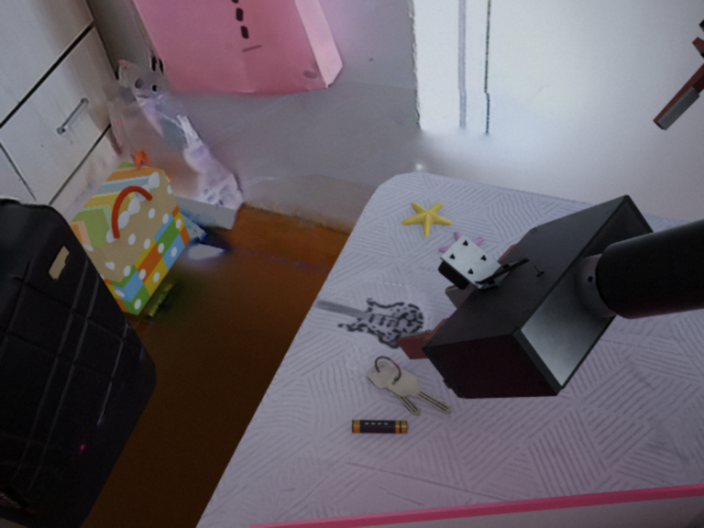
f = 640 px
Operator: What's nearer the camera in this picture, the yellow starfish located at (421, 217) or the battery located at (375, 427)?
Robot: the battery
Operator: Which sits in front relative to the camera, the spot at (606, 212) or the spot at (92, 223)?
Robot: the spot at (606, 212)
Operator: Find the distance between the spot at (47, 361) and the camera. Use inches. A rough figure will do.
Robot: roughly 35 in
Operator: Is distance camera to the spot at (445, 269) smaller than 8 in? Reply YES or NO.
Robot: NO
